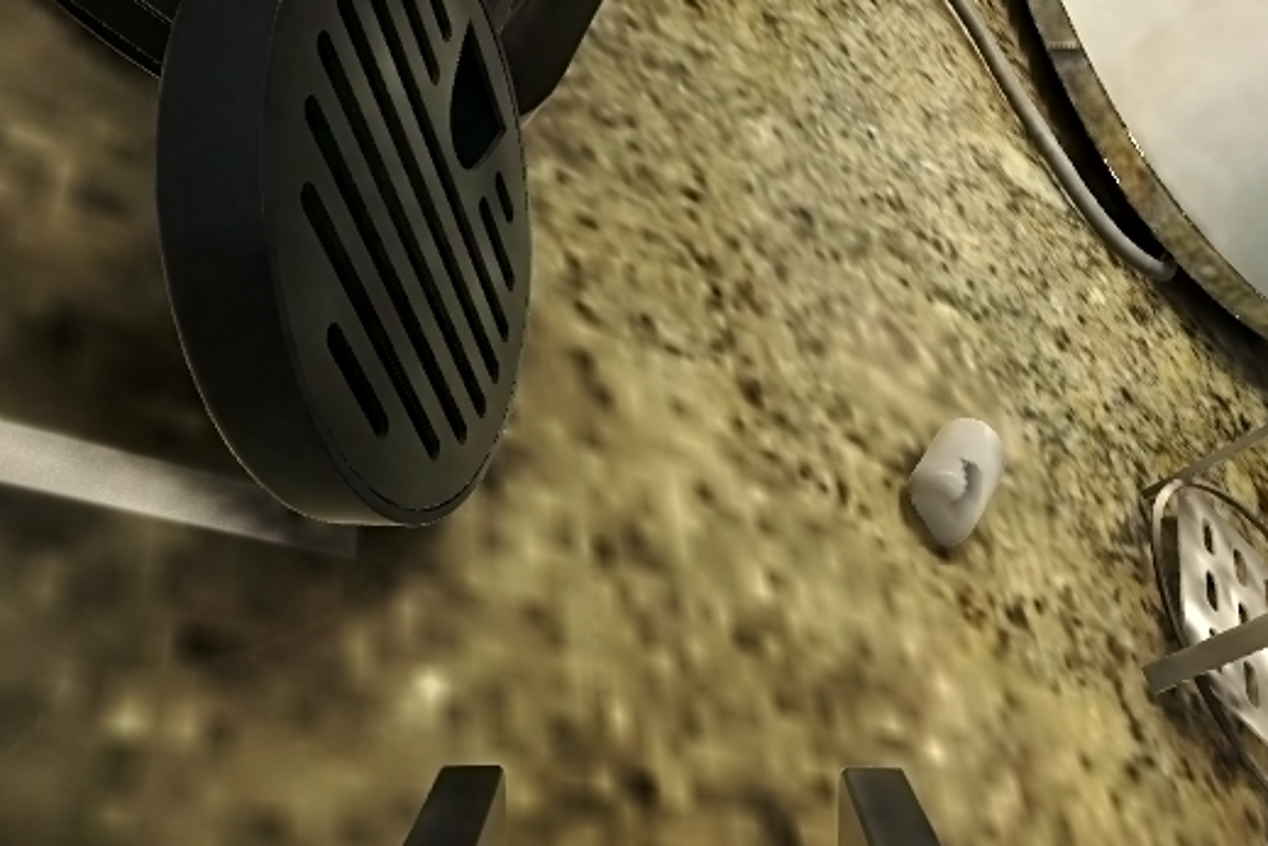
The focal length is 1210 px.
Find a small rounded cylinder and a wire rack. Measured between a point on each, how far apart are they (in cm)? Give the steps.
Small rounded cylinder: pixel (944, 468), depth ≈ 28.8 cm
Wire rack: pixel (1193, 558), depth ≈ 35.6 cm
Difference in the image plane ≈ 9.4 cm
Depth difference = 35.6 - 28.8 = 6.8 cm
Distance = √(difference in the image plane² + depth difference²) = √(9.4² + 6.8²) = 11.6 cm
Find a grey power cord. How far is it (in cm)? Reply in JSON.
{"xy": [1044, 143], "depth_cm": 48.1}
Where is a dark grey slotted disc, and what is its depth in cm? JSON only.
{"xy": [311, 289], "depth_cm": 14.6}
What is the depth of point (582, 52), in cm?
30.6
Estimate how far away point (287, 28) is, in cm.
14.0
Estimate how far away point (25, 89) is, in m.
0.194
